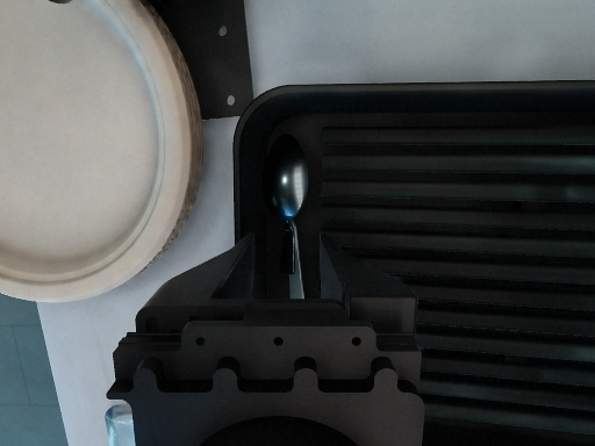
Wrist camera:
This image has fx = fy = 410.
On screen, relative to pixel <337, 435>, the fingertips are higher.
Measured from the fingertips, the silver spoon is 1.6 inches away.
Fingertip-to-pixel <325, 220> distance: 1.6 inches.
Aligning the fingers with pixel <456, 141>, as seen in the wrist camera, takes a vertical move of 1.9 inches up.
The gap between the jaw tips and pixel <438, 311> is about 3.8 inches.
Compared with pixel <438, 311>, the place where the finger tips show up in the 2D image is higher.
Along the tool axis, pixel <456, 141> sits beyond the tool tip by 0.9 inches.
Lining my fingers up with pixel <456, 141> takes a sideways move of 3.4 inches to the right.
